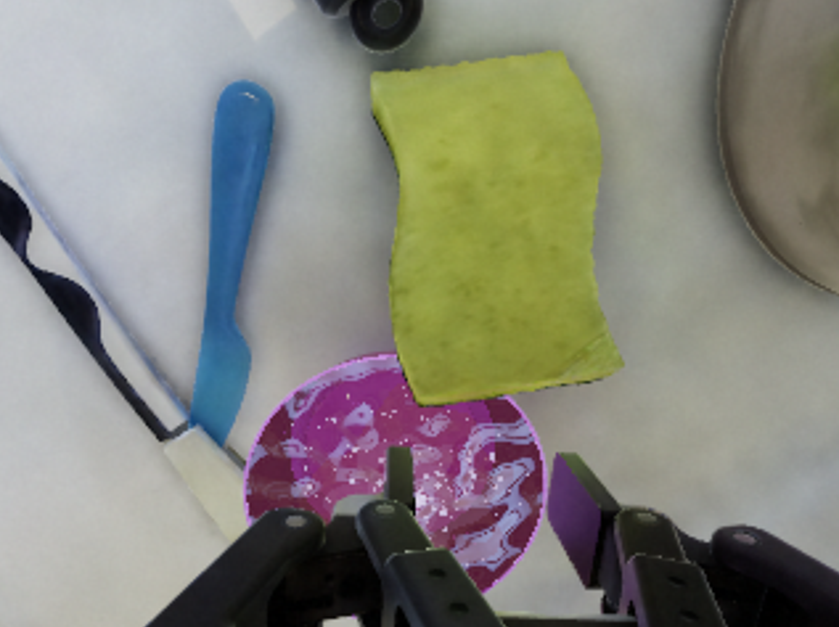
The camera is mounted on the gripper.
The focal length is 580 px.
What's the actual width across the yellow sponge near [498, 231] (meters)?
0.068 meters wide.

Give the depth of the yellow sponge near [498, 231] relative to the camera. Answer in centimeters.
Estimated at 19.3 centimeters.

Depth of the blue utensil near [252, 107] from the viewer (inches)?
The blue utensil near [252, 107] sits about 8.4 inches away.

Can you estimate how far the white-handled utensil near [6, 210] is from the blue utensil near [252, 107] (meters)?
~0.104 meters

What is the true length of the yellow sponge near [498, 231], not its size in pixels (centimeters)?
Best guess, 11.6 centimeters.

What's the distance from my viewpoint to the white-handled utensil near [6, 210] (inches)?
Depth: 8.8 inches.

